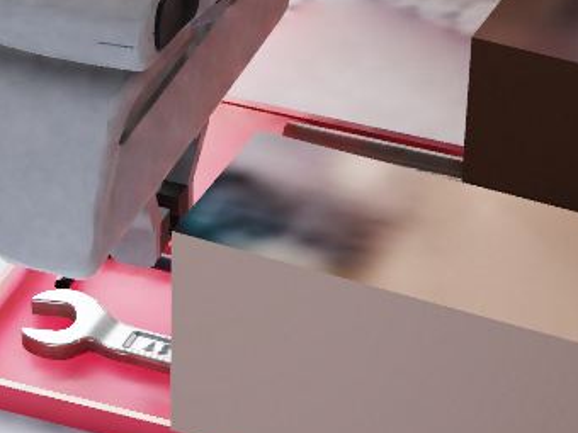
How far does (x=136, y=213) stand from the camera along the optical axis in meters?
1.047

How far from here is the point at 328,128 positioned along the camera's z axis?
1.232 meters

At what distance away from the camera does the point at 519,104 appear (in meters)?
0.680

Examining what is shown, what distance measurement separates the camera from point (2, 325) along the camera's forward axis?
3.690ft

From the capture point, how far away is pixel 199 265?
0.677 m

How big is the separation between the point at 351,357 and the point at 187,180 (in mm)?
454

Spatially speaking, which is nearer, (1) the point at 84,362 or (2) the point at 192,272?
(2) the point at 192,272

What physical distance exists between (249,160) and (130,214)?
343 millimetres

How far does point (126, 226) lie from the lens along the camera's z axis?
1040 millimetres

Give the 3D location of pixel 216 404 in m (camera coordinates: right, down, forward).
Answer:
(-0.016, 0.042, 0.696)

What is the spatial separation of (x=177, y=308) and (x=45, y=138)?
1.037 ft

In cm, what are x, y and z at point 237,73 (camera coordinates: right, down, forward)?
(-1.8, -5.1, 112.0)

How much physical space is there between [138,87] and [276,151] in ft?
0.981

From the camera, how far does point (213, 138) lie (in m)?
1.221

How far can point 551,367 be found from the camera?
2.138 ft

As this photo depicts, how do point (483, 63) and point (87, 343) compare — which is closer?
point (483, 63)

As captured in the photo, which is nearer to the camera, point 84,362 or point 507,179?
point 507,179

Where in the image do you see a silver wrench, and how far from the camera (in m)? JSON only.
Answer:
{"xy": [92, 335], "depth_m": 1.109}
